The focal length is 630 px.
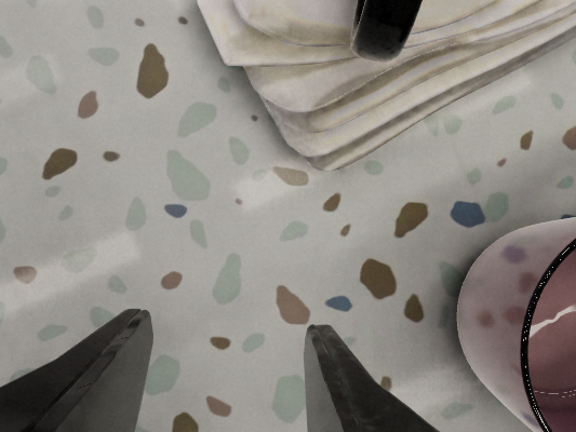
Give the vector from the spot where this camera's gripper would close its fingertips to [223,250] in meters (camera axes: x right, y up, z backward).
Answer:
(-0.015, 0.006, -0.140)

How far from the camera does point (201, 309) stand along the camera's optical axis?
281 millimetres

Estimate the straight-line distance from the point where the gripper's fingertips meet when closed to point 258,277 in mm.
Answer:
140

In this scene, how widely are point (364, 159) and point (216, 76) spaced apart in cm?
7.7

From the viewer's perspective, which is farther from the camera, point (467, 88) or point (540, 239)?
point (467, 88)

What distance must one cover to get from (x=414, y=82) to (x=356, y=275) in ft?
0.29

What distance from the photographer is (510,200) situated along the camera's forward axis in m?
0.28

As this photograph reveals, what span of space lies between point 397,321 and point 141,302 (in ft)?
0.38

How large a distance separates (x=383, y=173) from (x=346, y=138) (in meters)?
0.03

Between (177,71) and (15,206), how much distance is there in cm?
9.5

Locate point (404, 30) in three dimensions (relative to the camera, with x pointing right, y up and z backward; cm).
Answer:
(3.5, 5.6, -19.1)

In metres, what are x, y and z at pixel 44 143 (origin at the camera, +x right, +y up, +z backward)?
(-0.110, 0.033, -0.281)

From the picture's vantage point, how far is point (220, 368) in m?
0.28

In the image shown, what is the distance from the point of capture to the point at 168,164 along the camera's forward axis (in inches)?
11.12

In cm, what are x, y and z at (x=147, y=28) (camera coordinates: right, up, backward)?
(-6.4, 8.5, -28.4)

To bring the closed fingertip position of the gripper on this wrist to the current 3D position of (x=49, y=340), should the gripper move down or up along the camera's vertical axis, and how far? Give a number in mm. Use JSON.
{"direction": "down", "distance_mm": 35}

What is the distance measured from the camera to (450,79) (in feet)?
0.87

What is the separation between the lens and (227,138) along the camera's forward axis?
0.929 feet

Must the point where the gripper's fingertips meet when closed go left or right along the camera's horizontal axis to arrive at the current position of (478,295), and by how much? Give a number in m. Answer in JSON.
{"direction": "right", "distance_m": 0.088}

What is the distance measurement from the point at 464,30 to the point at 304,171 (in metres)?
0.09

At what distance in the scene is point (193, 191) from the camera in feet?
0.93

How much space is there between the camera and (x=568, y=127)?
0.941 ft

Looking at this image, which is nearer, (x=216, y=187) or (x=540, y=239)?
(x=540, y=239)

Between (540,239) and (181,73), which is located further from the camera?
(181,73)

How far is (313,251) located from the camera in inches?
11.12
